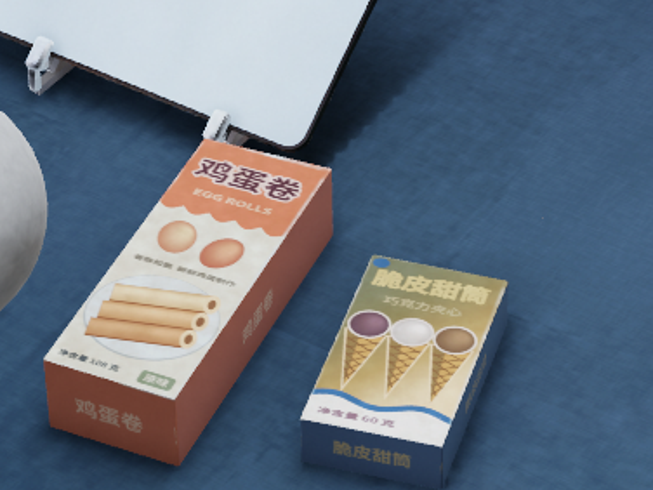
The camera is separated from pixel 120,470 by 1.75 metres.
The distance from the camera to the white stand at 42,51 is 2.00 metres.
In this image, the depth of pixel 631,228 is roughly 1.91 metres.
The distance from the camera to pixel 560,86 is 2.02 metres.
Pixel 483,16 and pixel 622,410 differ in depth, and the closer of them is pixel 622,410.
Looking through the camera, pixel 263,112 is about 1.94 metres away.
The vector from pixel 263,112 to the white stand at 42,51 has a length of 0.16 metres.
The camera is separated from pixel 141,106 by 2.01 metres.
